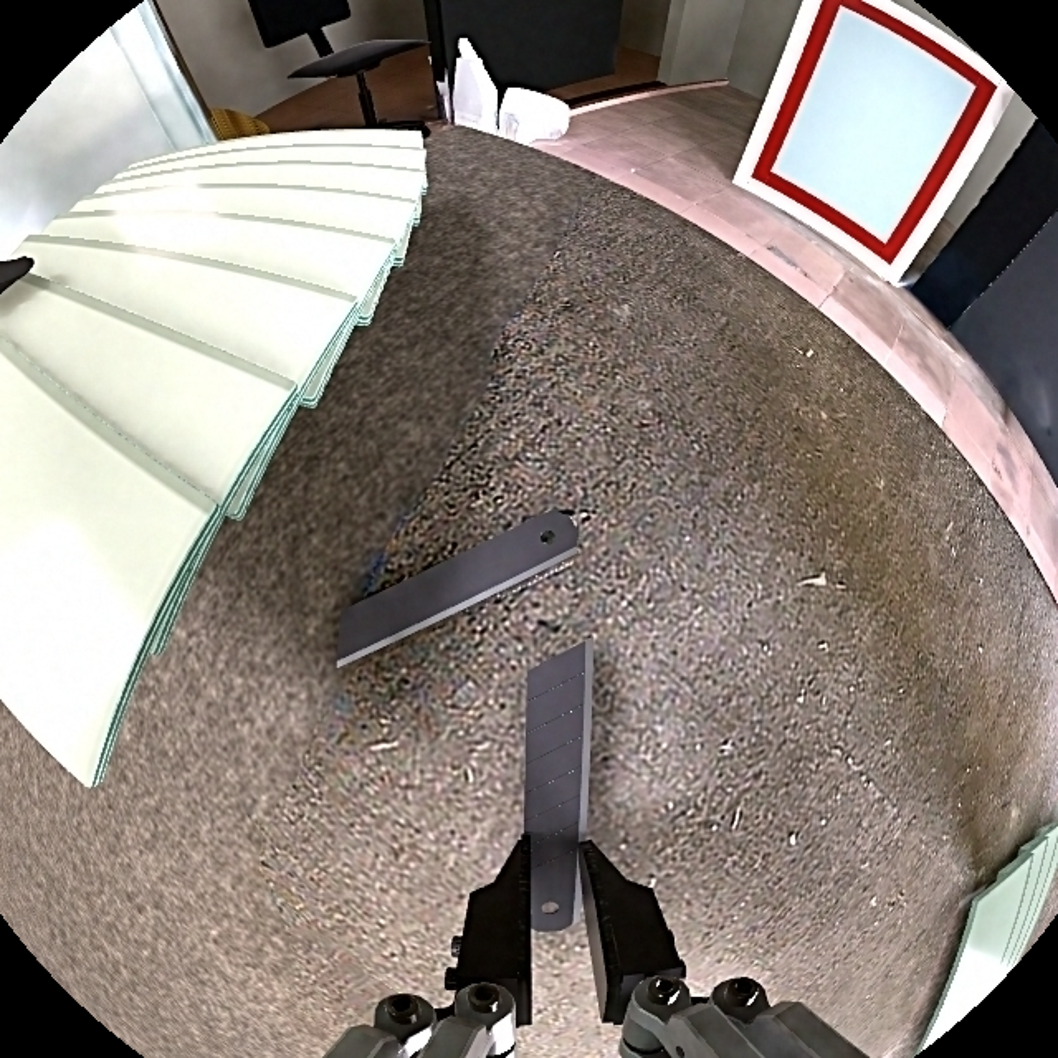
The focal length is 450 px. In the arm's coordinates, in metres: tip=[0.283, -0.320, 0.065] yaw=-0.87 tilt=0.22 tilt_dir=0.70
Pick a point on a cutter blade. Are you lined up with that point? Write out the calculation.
Cutter blade: pixel (400, 599)
Spot straight below the gripper: (550, 819)
Error right in the picture ≈ -0.052 m
Error up in the picture ≈ 0.076 m
Picture right, in the arm's axes = (cos(yaw), sin(yaw)) = (cos(-0.87), sin(-0.87)) = (0.645, -0.764)
Picture up, in the arm's axes = (-sin(yaw), cos(yaw)) = (0.764, 0.645)
Move = error right × picture right + error up × picture up = -0.052 × (0.645, -0.764) + 0.076 × (0.764, 0.645) = (0.025, 0.089) m
Target = tip + move = (0.283, -0.320) + (0.025, 0.089) = (0.308, -0.231) m
Distance to move = √(0.025² + 0.089²) = 0.092 m
Lined up (within 0.02 m)? 0.092 ≥ 0.02, so no
